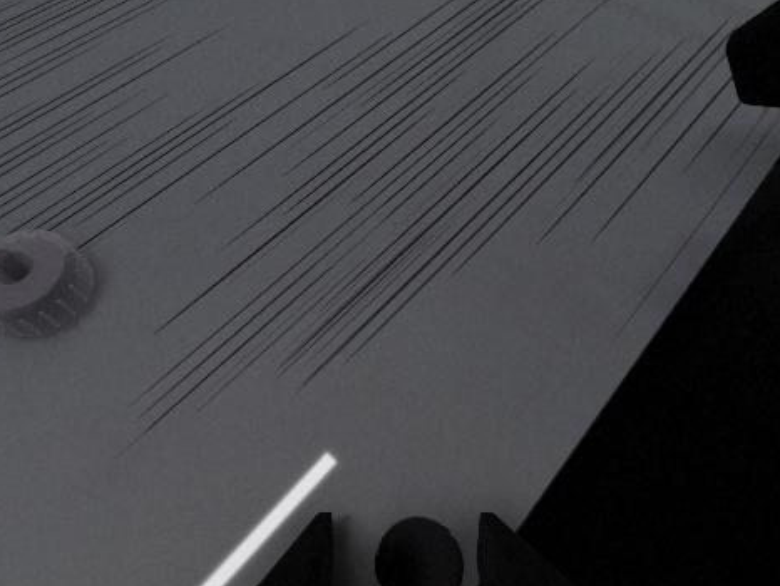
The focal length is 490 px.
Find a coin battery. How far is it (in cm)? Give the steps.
Position in the image: (420, 560)
Edge pixels: (374, 565), (463, 565)
Span in pixels = 463 - 374 = 89 px
Physical span ≈ 2.0 cm
Distance from the camera = focal length · physical span / span in pixels = 490 · 2.0 / 89 = 11.0 cm
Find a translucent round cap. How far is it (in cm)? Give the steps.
Position in the image: (29, 302)
Edge pixels: (27, 229), (27, 336)
Span in pixels = 336 - 229 = 107 px
Physical span ≈ 3.1 cm
Distance from the camera = focal length · physical span / span in pixels = 490 · 3.1 / 107 = 14.2 cm
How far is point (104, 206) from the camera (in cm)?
16.3
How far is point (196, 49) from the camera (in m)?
0.20
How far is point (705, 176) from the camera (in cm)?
16.9
